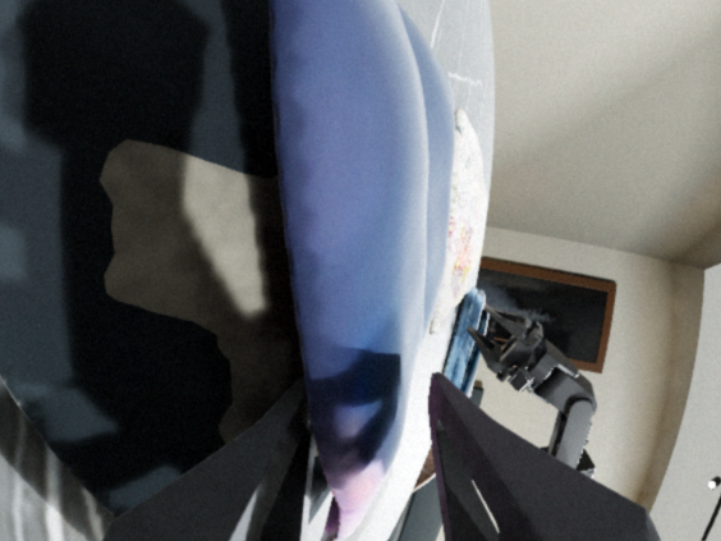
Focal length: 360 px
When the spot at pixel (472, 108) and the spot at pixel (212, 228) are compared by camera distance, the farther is the spot at pixel (472, 108).
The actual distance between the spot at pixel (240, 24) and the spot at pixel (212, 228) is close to 5 cm.
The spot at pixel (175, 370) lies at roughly 7 cm from the camera.
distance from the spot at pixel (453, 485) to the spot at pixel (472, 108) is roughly 62 cm
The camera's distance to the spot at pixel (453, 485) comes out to 8 cm.
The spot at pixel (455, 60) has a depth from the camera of 40 cm.
